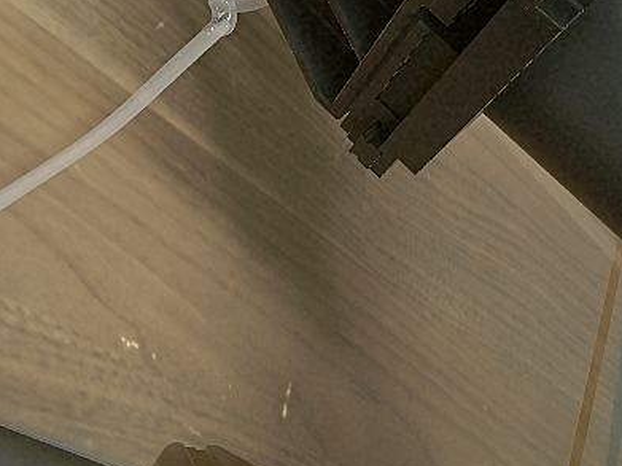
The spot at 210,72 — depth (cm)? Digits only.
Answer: 32.9
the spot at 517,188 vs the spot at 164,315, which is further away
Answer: spot at 517,188
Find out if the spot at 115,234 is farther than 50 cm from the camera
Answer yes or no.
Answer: No
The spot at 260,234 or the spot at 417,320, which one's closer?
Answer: spot at 260,234
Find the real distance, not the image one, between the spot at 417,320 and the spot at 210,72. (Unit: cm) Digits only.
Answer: 16.7
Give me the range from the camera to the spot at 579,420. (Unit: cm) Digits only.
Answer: 58.2
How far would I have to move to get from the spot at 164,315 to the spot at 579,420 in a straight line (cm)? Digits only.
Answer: 34.2
